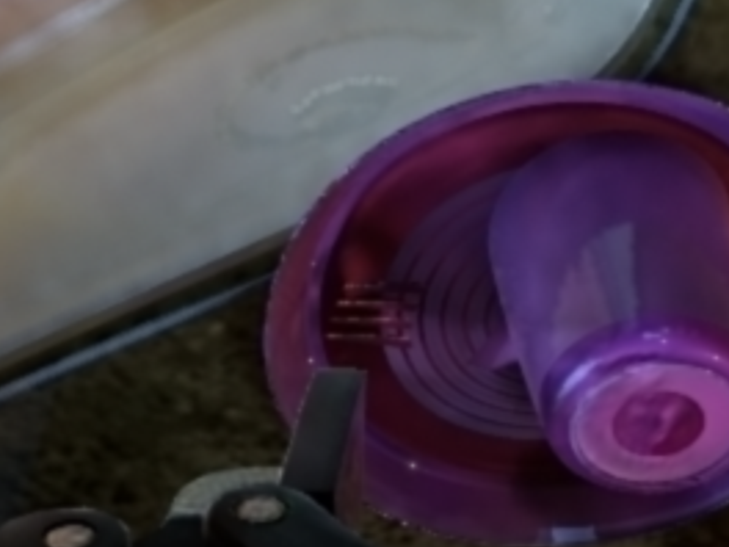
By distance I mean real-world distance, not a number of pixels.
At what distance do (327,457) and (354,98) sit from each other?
25.8 cm

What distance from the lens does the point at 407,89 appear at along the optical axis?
0.36m

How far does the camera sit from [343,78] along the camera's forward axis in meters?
0.39

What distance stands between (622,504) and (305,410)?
26.9 centimetres

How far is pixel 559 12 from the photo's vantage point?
0.34 m

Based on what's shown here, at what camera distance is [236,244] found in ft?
1.21

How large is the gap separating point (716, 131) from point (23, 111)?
13.74 inches

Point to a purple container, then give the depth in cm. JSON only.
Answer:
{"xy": [633, 266], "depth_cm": 26.4}

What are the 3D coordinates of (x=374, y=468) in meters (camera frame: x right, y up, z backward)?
(0.004, -0.068, -0.378)

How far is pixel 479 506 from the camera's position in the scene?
38.9 centimetres

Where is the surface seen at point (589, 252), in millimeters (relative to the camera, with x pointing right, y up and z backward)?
(58, 5, -272)

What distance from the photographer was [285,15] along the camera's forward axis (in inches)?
17.25

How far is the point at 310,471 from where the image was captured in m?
0.13

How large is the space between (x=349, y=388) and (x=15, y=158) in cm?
37.9

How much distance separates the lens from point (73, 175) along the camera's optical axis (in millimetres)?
445

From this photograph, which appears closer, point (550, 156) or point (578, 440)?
point (578, 440)
